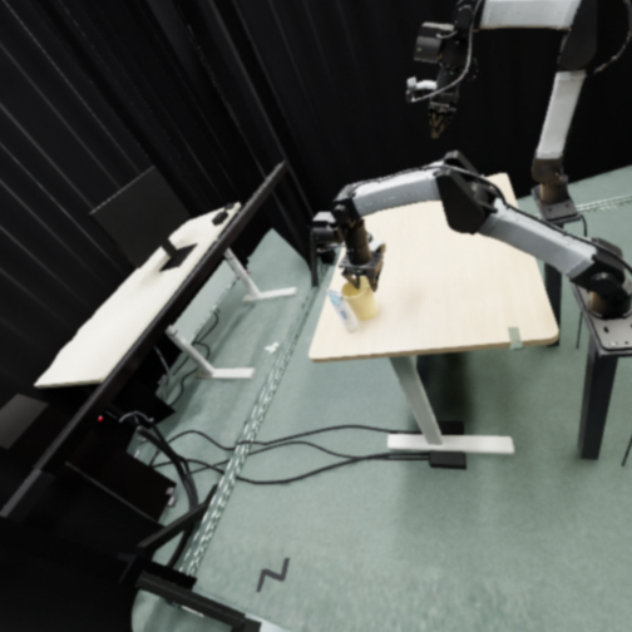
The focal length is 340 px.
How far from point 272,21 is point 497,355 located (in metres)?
2.075

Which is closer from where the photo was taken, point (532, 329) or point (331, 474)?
point (532, 329)

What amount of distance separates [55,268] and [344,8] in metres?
2.014

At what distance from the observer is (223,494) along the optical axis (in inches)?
56.28

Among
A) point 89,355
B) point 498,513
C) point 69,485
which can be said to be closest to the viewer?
point 498,513

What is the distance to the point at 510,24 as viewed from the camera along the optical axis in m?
0.744

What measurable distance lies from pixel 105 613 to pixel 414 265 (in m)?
1.557

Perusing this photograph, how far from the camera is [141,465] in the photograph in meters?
1.436

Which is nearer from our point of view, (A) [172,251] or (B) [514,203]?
(B) [514,203]

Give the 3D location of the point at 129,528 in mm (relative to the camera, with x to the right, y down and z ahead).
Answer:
(-717, 819, 1315)

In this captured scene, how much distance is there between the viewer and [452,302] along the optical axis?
0.883 metres

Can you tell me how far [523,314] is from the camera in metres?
0.767

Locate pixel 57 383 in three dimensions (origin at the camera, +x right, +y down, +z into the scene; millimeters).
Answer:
(-1153, 299, 1523)

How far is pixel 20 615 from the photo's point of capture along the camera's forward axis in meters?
0.938

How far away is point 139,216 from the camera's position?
1831 mm

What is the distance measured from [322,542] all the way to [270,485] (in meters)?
0.333

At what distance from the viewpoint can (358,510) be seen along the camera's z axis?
1203 millimetres

